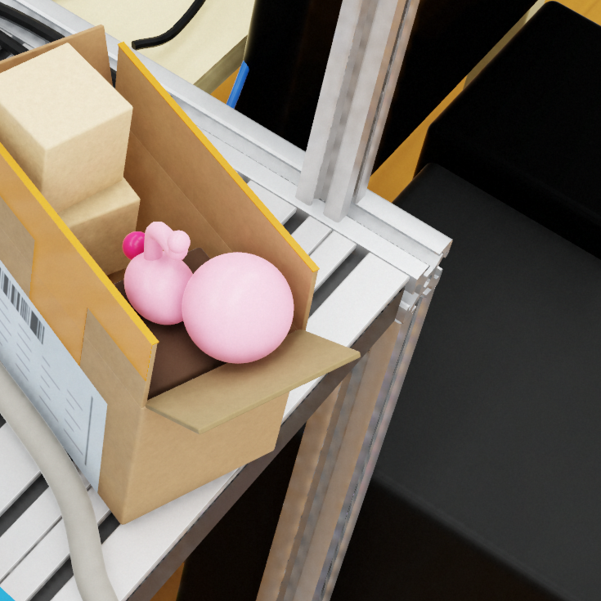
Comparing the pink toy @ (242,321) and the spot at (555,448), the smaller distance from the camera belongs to the pink toy @ (242,321).
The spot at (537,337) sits 1.499 m from the camera.
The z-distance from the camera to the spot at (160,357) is 0.951 m.
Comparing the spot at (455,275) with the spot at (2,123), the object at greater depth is the spot at (455,275).
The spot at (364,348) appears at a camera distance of 1.143 m.
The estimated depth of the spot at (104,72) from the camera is 1.034 m.
